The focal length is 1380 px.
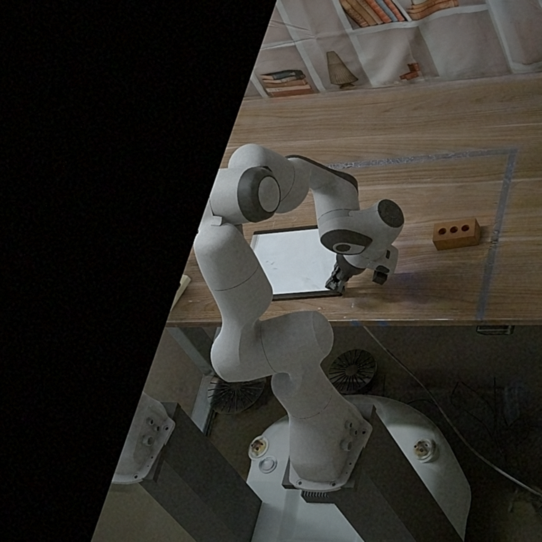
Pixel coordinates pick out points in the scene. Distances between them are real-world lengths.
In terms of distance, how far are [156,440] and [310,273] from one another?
541mm

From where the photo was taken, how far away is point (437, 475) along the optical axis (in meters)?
3.504

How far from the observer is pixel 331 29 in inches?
138.55

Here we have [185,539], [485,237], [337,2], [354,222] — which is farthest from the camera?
[185,539]

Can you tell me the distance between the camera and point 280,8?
3.505 metres

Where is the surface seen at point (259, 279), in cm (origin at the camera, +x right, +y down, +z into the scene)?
(-2.2, 1.7, 266.6)

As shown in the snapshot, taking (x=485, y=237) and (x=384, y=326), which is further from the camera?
(x=384, y=326)

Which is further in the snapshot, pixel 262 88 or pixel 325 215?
pixel 262 88

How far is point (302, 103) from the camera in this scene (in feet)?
12.201

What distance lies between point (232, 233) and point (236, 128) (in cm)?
118.8

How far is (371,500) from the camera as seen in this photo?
122.42 inches

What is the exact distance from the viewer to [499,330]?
9.986 feet

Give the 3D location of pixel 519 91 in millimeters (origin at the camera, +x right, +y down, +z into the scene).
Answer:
(613, -442, 3415)

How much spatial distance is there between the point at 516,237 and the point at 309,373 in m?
0.667

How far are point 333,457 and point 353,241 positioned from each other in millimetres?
459

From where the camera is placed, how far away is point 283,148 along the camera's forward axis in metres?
3.643

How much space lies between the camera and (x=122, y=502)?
14.078ft
